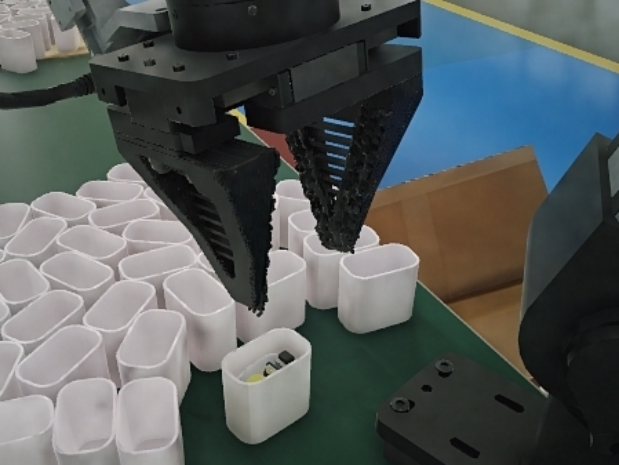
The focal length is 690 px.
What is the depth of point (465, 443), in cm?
32.4
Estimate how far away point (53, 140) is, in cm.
68.4
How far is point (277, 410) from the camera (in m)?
0.355
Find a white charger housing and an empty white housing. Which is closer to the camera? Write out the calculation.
White charger housing: at (270, 407), depth ~ 35.0 cm
Empty white housing: at (383, 295), depth ~ 41.7 cm
Compare the depths: 35.0 < 41.7
Closer: white charger housing
